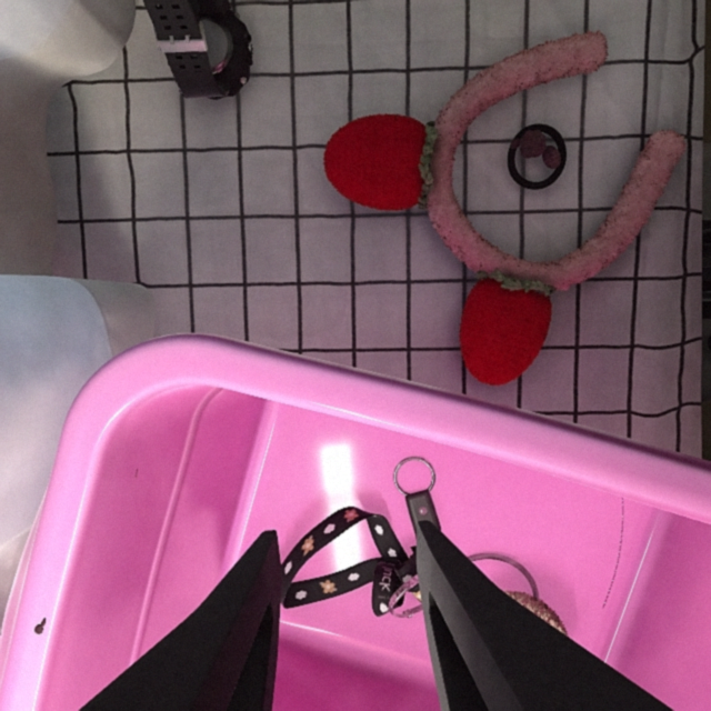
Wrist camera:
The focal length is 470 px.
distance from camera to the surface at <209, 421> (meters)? 0.232 m
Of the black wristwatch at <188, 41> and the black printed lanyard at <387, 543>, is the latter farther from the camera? yes
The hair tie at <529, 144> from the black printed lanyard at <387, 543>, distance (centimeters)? 29.0 cm
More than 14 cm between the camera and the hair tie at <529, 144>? yes
